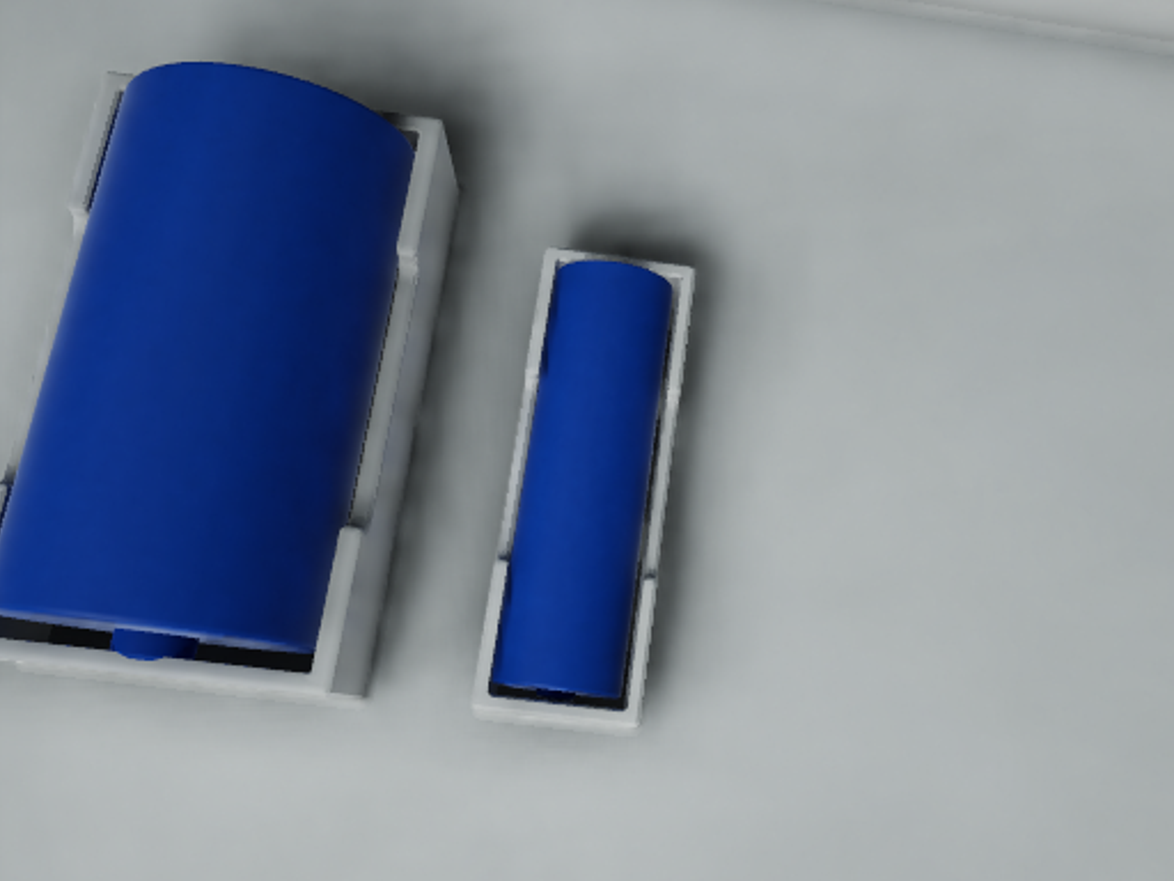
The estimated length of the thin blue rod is 5.0 centimetres.
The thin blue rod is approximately 1.4 centimetres in width.
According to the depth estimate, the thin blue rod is 14.6 centimetres from the camera.
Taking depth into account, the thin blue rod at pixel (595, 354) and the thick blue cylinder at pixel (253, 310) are 3.8 centimetres apart.
